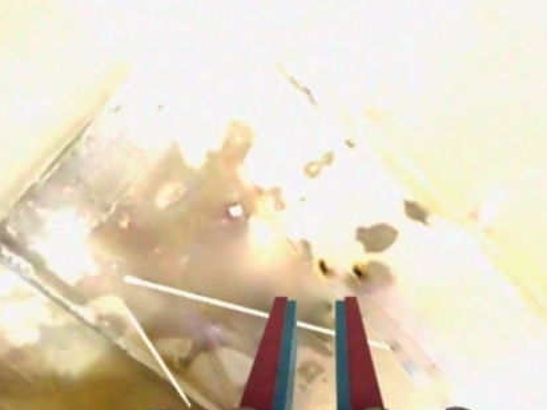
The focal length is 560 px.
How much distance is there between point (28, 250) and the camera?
0.227 metres

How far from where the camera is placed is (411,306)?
9.07 inches

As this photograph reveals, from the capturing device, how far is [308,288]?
0.229 meters

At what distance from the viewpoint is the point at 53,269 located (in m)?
0.230

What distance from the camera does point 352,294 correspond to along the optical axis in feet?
0.752

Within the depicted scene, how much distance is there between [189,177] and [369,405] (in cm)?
11.5

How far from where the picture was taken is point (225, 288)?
23.0 cm

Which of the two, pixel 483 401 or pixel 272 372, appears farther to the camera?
pixel 483 401

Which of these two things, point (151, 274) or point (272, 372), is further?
point (151, 274)

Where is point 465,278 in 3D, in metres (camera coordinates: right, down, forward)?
(0.080, 0.031, 0.226)

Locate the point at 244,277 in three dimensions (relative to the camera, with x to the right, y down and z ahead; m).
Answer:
(-0.012, 0.030, 0.228)

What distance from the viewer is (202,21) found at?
199 mm

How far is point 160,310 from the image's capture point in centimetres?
23.4

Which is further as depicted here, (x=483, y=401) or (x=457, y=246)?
(x=483, y=401)

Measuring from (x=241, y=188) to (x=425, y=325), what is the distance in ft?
0.320

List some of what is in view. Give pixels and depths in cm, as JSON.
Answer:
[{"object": "long thin stick", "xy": [133, 281], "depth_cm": 22.7}, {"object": "stained sheet", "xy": [284, 210], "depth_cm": 21.9}]

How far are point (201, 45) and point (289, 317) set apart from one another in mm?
98

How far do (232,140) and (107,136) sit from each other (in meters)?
0.045
